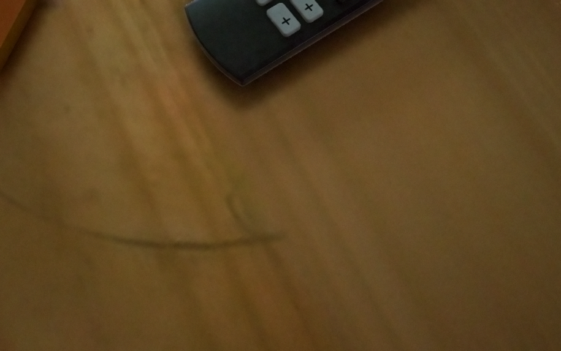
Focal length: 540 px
How far is point (349,321) from where the picture was taken? (in mm)
approximately 171mm
i need the depth for point (204,199)
(in mm)
approximately 182mm
Checking: how far is point (143,284) from my camera right now? (in mm)
approximately 172mm
For this image, determine the depth of point (121,322). (in mm)
approximately 168mm
